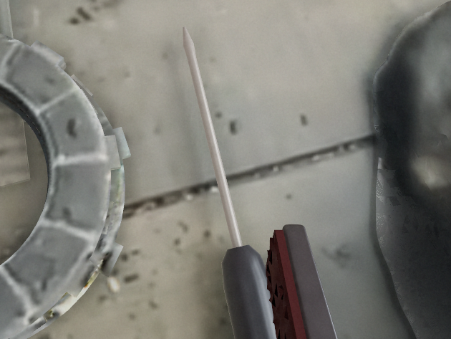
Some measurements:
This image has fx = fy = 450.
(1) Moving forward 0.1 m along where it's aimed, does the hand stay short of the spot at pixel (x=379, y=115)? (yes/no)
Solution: no
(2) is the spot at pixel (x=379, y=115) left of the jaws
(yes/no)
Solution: no
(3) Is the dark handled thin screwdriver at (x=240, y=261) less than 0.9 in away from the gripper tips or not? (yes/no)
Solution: no
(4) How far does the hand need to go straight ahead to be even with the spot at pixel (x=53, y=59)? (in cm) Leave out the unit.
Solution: 6.9
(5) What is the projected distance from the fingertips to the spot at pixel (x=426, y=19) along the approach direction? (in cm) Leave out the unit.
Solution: 11.2
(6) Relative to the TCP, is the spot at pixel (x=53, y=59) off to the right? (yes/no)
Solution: no
